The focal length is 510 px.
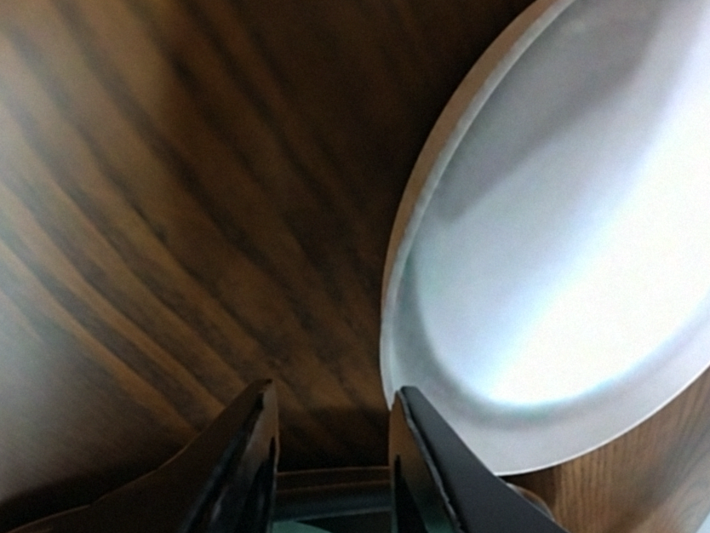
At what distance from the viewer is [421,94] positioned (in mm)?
102

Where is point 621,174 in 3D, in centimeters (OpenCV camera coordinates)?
(7.4, -2.6, 12.7)

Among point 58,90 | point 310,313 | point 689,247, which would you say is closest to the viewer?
point 58,90

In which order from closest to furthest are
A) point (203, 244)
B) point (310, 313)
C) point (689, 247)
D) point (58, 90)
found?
point (58, 90)
point (203, 244)
point (310, 313)
point (689, 247)

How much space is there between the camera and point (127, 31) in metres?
0.077

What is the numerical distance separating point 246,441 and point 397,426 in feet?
0.099

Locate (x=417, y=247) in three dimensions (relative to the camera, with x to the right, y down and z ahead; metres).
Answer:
(0.015, -0.005, 0.120)

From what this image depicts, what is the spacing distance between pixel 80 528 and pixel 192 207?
7.1 cm

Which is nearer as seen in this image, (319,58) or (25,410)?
(319,58)

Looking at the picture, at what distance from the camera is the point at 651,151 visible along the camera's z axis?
126 mm

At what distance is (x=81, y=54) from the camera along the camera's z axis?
0.252 feet

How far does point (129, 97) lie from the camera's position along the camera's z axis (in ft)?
0.277

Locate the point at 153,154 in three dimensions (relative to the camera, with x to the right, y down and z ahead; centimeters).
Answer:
(-3.9, -2.2, 9.2)

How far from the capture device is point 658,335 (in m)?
0.188

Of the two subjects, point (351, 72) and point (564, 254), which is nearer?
point (351, 72)

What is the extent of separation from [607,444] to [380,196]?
221mm

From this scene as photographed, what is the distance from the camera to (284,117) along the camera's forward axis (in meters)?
0.097

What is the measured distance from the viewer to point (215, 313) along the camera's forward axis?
4.64 inches

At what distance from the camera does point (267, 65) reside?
8.9cm

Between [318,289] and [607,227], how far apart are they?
3.37 inches

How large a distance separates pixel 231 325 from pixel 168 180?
0.041m
